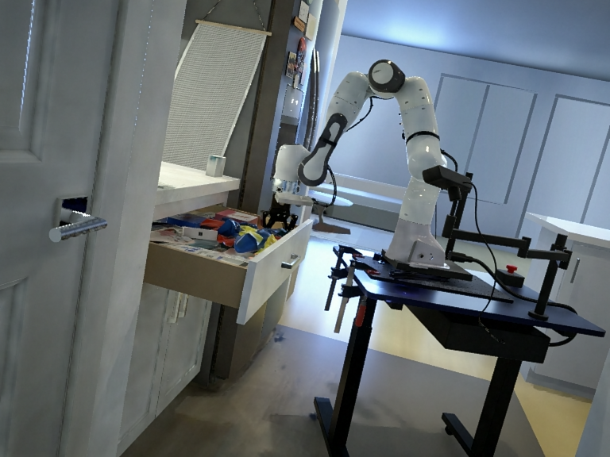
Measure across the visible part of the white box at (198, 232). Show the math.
Actual size ≈ 9.8 cm
Edges: (182, 231), (216, 235)
Size in pixels = √((216 - 182)² + (235 - 231)²) = 34 px
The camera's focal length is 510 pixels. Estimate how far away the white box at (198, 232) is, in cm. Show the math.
Depth = focal length · actual size / size in pixels = 510 · 9.8 / 34 = 147.0 cm
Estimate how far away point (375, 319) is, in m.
3.54
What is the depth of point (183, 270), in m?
1.23
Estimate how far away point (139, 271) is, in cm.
114.7
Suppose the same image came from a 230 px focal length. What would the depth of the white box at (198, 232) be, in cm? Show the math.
Depth = focal length · actual size / size in pixels = 230 · 9.8 / 34 = 66.3 cm
